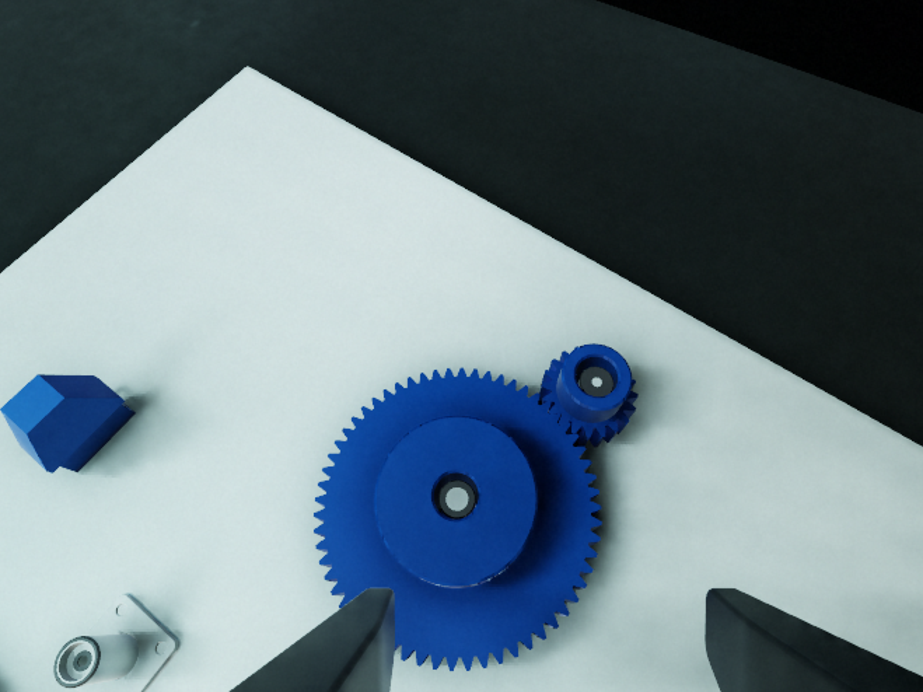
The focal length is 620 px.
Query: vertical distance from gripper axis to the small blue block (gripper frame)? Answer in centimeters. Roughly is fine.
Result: up 2 centimetres
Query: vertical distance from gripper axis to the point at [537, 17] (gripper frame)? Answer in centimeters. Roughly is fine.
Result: up 15 centimetres
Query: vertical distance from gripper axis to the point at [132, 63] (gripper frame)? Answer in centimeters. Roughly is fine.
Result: up 13 centimetres
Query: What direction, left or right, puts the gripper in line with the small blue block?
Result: left
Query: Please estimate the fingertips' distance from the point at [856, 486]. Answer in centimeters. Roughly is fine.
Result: 9 centimetres
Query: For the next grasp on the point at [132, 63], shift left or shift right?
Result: left
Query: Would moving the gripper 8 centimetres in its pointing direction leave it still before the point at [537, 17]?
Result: yes
